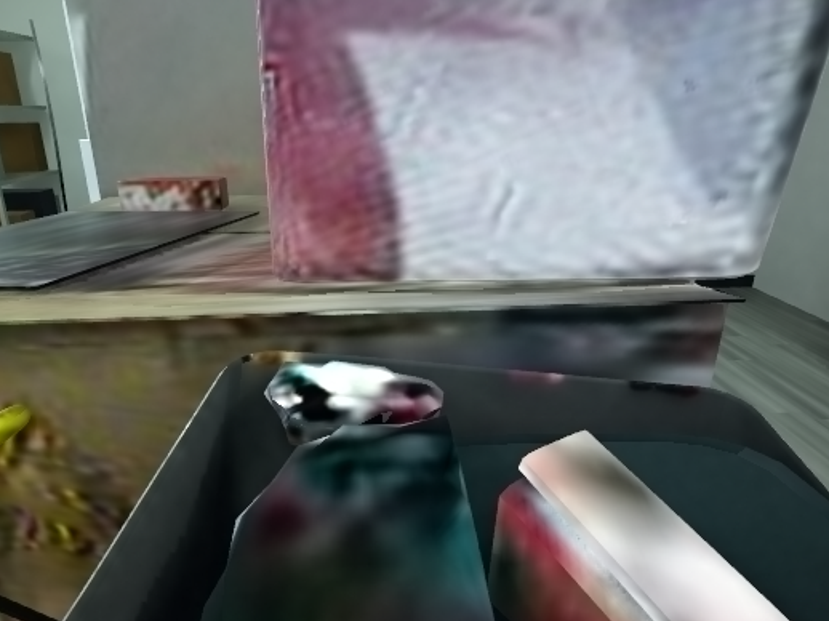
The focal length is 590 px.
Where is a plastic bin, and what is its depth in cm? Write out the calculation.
Position in the image: (576, 28)
Opposite edges: (259, 74), (822, 74)
Size in the image = 822 - 259 = 563 px
True size ≈ 43.1 cm
Depth = focal length * true size / size in the image = 590 * 43.1 / 563 = 45.2 cm
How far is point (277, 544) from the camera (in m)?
0.246
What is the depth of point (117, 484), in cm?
49.8
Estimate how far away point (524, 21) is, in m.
0.433
